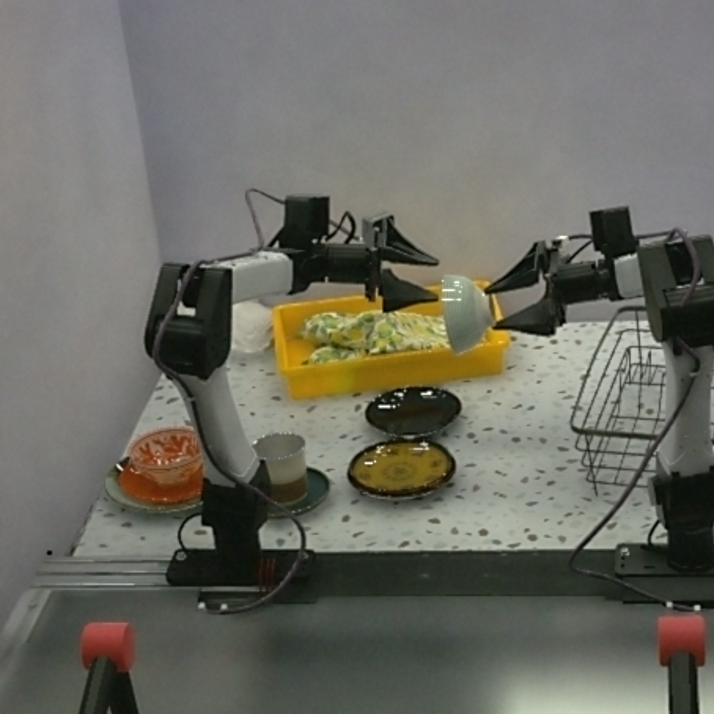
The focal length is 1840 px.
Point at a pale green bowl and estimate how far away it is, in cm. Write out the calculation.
Location: (460, 316)
Edges: (468, 279), (468, 350)
Span in pixels = 350 - 279 = 71 px
Physical span: about 9.8 cm
Distance from the camera = focal length * physical span / span in pixels = 1840 * 9.8 / 71 = 254.0 cm
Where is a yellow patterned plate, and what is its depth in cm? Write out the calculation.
Location: (392, 474)
Edges: (349, 465), (451, 465)
Span in pixels = 451 - 349 = 102 px
Physical span: about 15.1 cm
Distance from the camera = focal length * physical span / span in pixels = 1840 * 15.1 / 102 = 272.4 cm
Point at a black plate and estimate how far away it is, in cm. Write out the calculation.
Location: (419, 414)
Edges: (364, 416), (462, 407)
Span in pixels = sqrt((462 - 364)^2 + (416 - 407)^2) = 98 px
Physical span: about 15.1 cm
Distance from the camera = focal length * physical span / span in pixels = 1840 * 15.1 / 98 = 283.5 cm
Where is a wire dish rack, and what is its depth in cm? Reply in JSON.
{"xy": [596, 431], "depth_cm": 254.2}
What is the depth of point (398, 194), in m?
3.073
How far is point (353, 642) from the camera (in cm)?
234.6
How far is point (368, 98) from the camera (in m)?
2.996
